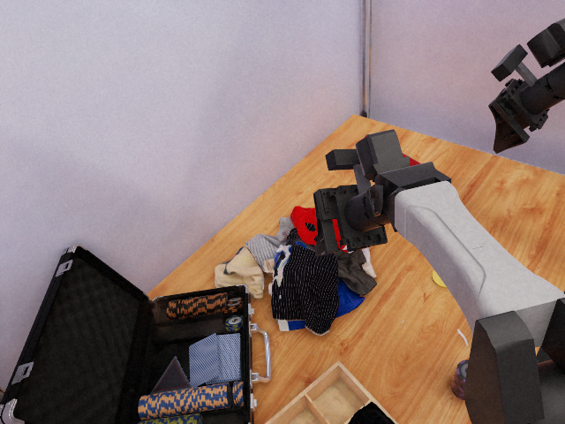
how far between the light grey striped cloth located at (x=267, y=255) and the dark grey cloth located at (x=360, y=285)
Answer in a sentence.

Measured in 3D, the distance from the light grey striped cloth located at (x=267, y=255) to the dark grey cloth located at (x=360, y=285) is 21.1 cm.

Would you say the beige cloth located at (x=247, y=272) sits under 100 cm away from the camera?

yes

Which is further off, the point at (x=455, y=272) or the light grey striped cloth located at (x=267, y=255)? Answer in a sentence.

In this photo, of the point at (x=455, y=272) and the light grey striped cloth located at (x=267, y=255), the more distant one is the light grey striped cloth located at (x=267, y=255).

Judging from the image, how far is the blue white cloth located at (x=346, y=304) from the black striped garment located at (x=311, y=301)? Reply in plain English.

Straight-line distance, the blue white cloth located at (x=346, y=304) to the black striped garment located at (x=311, y=301): 7.8 cm.

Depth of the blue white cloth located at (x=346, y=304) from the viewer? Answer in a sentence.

Relative to the camera, the blue white cloth located at (x=346, y=304) sits at a depth of 80.0 cm.

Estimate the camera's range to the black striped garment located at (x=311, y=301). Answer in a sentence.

Seen from the camera, the black striped garment located at (x=311, y=301) lies at a depth of 77.3 cm.

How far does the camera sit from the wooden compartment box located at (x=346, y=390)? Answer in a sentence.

The camera is separated from the wooden compartment box located at (x=346, y=390) by 68.9 cm.

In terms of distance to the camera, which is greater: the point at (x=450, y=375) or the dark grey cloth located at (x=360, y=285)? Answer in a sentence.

Of the two, the point at (x=450, y=375) and the dark grey cloth located at (x=360, y=285), the farther is the dark grey cloth located at (x=360, y=285).

